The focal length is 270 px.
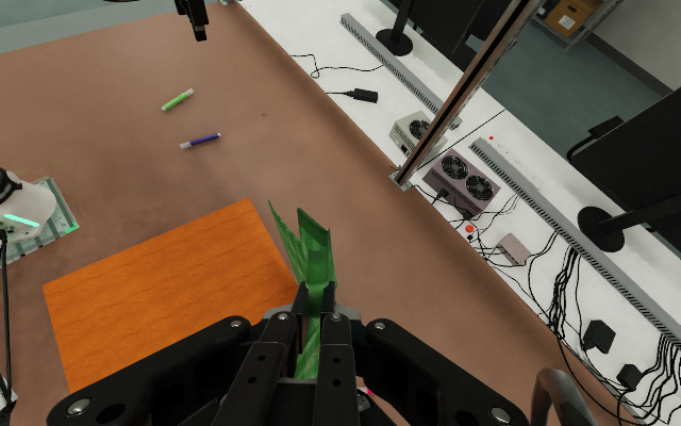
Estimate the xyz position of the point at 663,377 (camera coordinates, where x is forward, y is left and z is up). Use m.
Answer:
(0.877, -1.060, -0.540)

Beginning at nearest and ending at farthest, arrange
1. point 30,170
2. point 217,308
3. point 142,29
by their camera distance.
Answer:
point 217,308 < point 30,170 < point 142,29

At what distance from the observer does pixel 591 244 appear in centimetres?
100.1

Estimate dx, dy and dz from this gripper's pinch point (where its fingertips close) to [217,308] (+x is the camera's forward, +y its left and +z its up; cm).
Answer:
(47.4, 27.9, -17.6)

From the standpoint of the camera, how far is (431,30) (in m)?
1.189

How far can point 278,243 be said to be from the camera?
2.722ft

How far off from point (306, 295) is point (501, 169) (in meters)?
1.179

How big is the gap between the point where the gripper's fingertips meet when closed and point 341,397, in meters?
0.091

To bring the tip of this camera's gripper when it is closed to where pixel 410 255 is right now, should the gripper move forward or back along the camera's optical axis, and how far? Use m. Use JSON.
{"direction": "forward", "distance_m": 0.726}

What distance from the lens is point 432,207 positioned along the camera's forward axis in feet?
3.223

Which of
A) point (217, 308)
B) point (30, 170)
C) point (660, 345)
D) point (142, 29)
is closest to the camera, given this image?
point (217, 308)

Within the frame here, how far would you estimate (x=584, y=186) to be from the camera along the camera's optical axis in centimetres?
117.7

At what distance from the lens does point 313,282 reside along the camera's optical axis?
0.483ft

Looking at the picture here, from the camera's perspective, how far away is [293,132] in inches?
39.94

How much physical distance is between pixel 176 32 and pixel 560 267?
178.8 centimetres

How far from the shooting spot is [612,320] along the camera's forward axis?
932mm

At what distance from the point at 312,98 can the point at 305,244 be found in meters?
0.987

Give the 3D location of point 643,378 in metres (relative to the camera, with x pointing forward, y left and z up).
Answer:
(0.840, -0.951, -0.520)

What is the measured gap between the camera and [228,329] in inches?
4.19

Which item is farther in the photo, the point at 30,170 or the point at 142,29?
the point at 142,29

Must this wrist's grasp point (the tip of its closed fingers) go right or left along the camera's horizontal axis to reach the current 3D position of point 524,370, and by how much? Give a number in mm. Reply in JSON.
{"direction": "right", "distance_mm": 562}

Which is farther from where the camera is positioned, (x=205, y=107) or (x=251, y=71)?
(x=251, y=71)

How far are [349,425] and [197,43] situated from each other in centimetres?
143.6

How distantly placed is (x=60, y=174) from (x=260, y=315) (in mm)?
761

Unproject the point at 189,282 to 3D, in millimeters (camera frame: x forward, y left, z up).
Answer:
(649, 366, -169)

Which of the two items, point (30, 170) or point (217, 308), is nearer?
point (217, 308)

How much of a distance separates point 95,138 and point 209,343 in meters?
1.113
